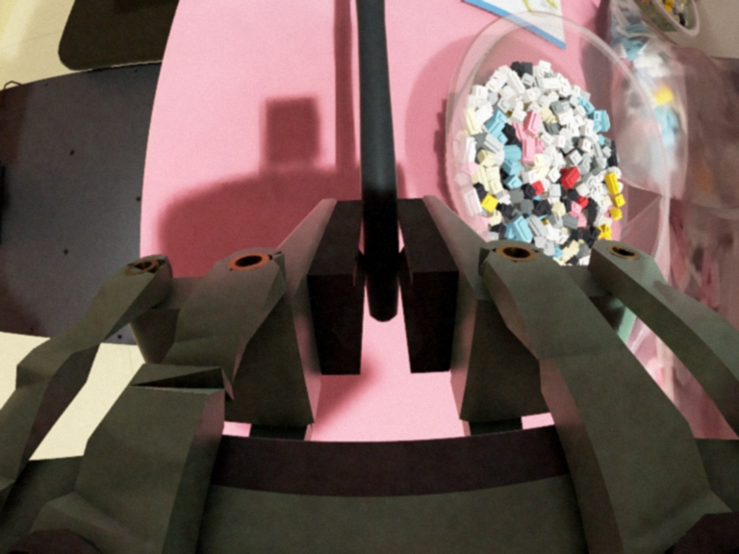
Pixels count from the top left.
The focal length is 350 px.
What distance separates point (448, 365) from the camera? I need it in millimetres.
64 mm
What is the true 3D distance from point (558, 188) to point (361, 134)? I need it in millimetres.
127 mm
Can you tell how far point (558, 188) is from the camera? I need it in millimetres.
170 mm
